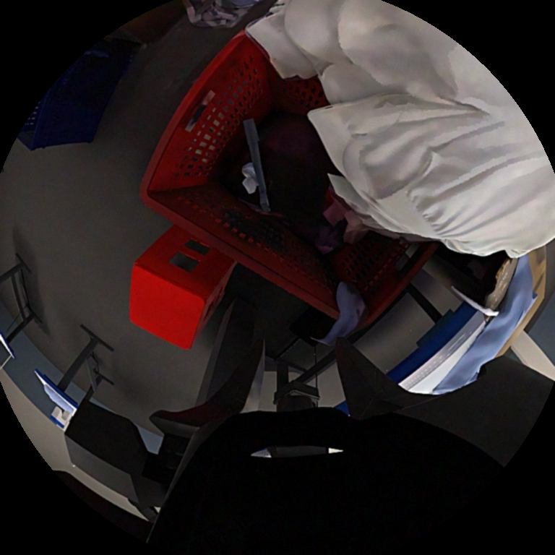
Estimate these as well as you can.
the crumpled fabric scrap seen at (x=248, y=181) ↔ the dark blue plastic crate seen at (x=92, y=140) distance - 116cm.
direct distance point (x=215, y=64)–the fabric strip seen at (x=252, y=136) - 27cm.
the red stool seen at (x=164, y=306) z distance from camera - 62cm.
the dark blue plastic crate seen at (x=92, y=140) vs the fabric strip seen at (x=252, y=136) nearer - The fabric strip.
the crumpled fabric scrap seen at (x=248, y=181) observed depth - 55cm.
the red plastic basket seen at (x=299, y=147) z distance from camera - 47cm.
